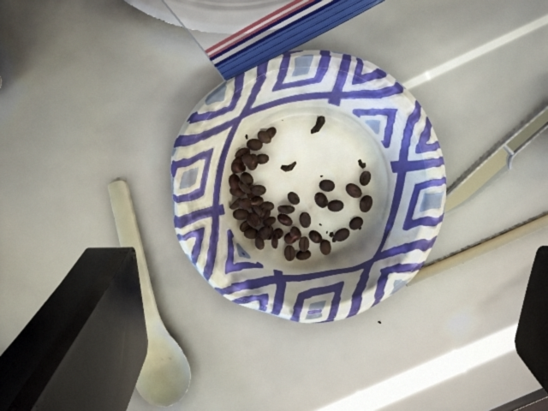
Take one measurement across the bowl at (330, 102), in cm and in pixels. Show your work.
True span ≈ 15.1 cm
Edges: (182, 248), (433, 130)
Span in pixels = √((433 − 182)² + (248 − 130)²) = 277 px
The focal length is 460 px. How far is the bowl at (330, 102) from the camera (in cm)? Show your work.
Distance from the camera = focal length × true span ÷ span in pixels = 460 × 15.1 ÷ 277 = 25.1 cm
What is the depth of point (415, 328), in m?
0.293
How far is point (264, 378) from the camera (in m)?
0.298
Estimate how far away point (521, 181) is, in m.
0.283
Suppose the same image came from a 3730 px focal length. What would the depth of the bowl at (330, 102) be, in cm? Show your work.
Distance from the camera = focal length × true span ÷ span in pixels = 3730 × 15.1 ÷ 277 = 203.3 cm
